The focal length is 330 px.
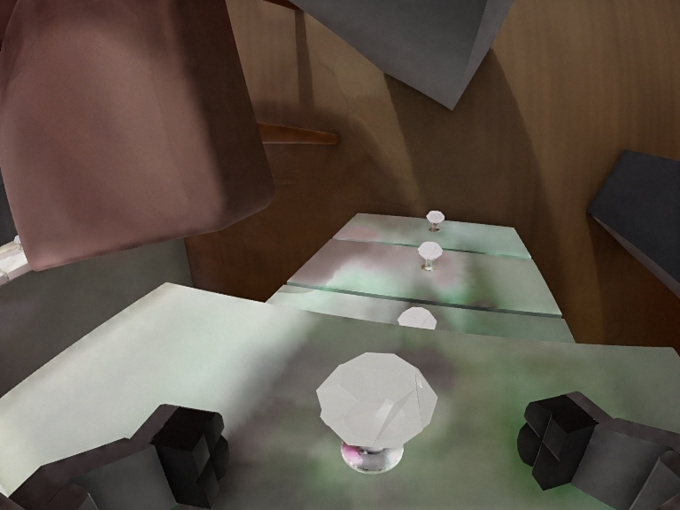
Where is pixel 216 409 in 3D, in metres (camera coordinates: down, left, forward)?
(0.049, 0.039, 0.091)

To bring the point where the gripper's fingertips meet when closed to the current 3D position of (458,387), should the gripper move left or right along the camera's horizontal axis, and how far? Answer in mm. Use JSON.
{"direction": "right", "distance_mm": 30}

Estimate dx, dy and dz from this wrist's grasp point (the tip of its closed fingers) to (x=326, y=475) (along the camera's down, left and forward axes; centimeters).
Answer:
(1.4, 1.3, 0.2)

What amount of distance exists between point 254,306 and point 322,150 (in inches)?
19.65

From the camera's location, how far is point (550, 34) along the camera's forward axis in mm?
389

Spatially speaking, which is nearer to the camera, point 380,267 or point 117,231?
point 117,231

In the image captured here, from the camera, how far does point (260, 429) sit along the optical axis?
8.5 cm

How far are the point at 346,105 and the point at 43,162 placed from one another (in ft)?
1.590

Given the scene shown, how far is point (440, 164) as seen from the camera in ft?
1.775

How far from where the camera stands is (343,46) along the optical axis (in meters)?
0.511

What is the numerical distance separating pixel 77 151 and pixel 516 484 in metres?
0.360

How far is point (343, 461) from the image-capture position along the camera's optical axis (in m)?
0.075

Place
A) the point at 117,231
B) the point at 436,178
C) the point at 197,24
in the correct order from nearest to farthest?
the point at 197,24, the point at 117,231, the point at 436,178

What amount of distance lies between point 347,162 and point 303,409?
0.545m

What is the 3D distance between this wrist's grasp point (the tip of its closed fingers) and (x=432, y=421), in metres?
0.026

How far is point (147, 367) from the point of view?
4.17 inches

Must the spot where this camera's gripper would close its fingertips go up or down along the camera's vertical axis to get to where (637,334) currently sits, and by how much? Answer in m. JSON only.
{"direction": "down", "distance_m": 0.134}

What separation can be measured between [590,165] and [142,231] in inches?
25.67

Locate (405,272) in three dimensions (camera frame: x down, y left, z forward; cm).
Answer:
(1.9, -7.0, 35.0)

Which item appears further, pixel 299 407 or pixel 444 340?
pixel 444 340

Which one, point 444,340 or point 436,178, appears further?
point 436,178

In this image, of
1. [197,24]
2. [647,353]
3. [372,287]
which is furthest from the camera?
[372,287]

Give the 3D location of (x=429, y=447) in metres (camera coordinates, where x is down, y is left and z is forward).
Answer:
(0.053, -0.025, 0.078)

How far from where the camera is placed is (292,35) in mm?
528

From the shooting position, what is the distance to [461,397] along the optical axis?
0.094m

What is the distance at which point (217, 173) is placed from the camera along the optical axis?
0.658 ft

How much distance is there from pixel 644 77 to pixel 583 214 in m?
0.297
